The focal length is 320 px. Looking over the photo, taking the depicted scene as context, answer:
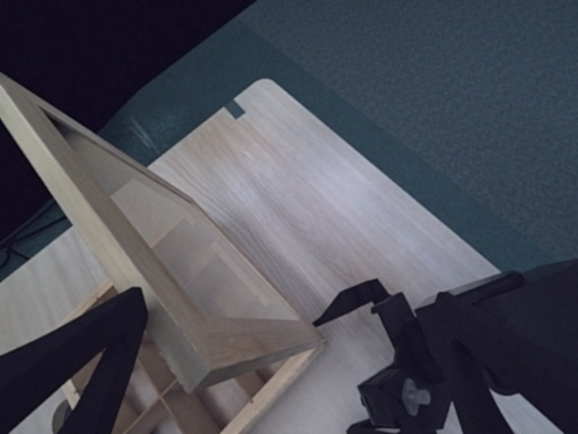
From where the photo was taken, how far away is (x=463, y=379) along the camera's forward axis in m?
0.094

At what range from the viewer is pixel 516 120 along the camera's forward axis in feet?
3.622

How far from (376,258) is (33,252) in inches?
57.75

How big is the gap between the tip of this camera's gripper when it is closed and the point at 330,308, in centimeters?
20.8

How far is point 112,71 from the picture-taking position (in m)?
1.411

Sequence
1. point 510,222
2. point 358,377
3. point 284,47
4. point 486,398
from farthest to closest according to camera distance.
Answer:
point 284,47 → point 510,222 → point 358,377 → point 486,398

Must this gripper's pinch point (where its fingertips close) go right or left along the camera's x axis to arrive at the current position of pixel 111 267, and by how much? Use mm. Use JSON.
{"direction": "left", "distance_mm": 68}

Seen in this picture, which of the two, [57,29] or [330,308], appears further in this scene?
[57,29]

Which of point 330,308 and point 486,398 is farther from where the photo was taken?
point 330,308

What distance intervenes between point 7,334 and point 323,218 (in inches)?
19.34

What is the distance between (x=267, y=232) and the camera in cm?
45.1

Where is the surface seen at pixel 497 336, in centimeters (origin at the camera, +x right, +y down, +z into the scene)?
(5.1, 2.9, 7.9)

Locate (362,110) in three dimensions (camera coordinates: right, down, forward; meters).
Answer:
(0.283, -0.410, 1.246)

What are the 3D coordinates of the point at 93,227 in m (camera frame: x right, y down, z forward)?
(-0.080, 0.004, 0.132)

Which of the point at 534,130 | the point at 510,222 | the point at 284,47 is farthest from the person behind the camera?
the point at 284,47

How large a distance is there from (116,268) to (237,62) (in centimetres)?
154.9

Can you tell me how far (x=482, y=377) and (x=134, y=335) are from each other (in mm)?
106

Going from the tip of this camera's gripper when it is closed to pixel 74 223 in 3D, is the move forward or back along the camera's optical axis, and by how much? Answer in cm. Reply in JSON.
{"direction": "forward", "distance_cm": 2.4}

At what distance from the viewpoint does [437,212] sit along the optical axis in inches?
41.10

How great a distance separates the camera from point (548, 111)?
3.590ft

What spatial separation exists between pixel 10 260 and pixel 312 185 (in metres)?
1.473

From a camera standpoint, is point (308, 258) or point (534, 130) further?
point (534, 130)

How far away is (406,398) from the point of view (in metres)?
0.200

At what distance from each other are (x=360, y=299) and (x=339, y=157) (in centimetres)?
23.5

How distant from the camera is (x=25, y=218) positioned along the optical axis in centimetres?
137.0

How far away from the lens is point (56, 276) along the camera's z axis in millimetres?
495

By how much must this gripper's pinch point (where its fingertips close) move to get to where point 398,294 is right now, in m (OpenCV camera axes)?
(0.106, 0.045, 0.203)
